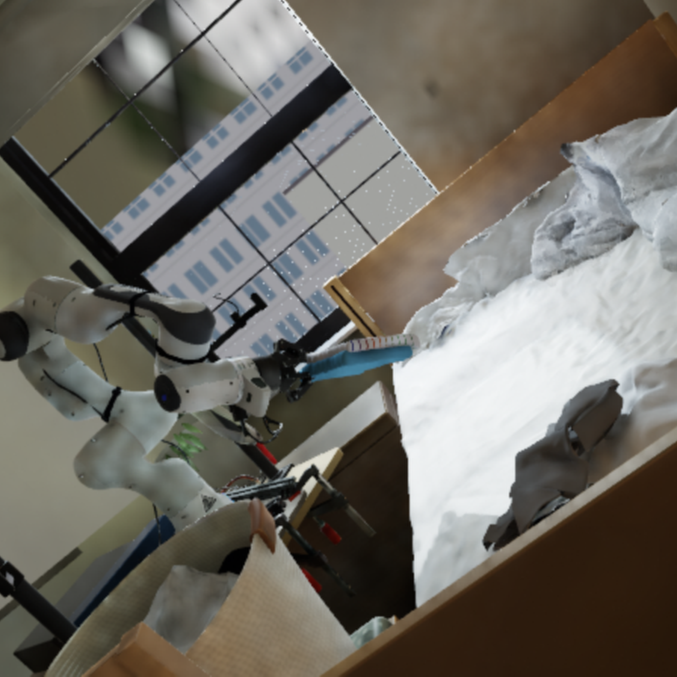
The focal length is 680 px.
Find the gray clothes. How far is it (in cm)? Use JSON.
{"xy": [593, 410], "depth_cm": 108.3}
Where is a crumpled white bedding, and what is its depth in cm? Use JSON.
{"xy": [432, 315], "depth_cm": 223.1}
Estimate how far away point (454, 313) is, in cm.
220.9
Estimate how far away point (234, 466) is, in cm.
254.4
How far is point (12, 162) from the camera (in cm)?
264.2
